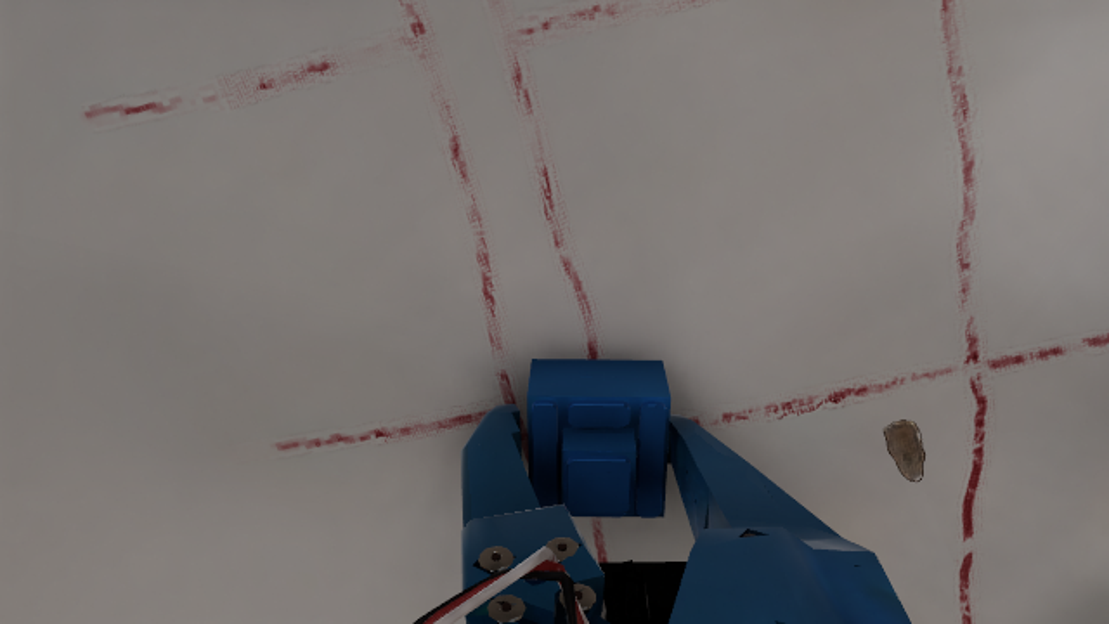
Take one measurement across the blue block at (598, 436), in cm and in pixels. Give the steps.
Real span ≈ 3.8 cm
Edges: (598, 359), (598, 516)
Span in pixels = 516 - 359 = 157 px
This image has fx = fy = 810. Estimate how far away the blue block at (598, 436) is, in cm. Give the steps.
Distance from the camera = focal length · real span / span in pixels = 810 · 3.8 / 157 = 19.6 cm
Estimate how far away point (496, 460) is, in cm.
16.8
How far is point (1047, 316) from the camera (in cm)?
19.2
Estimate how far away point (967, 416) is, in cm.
20.2
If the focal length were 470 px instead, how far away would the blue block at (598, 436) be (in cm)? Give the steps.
Distance from the camera = focal length · real span / span in pixels = 470 · 3.8 / 157 = 11.4 cm
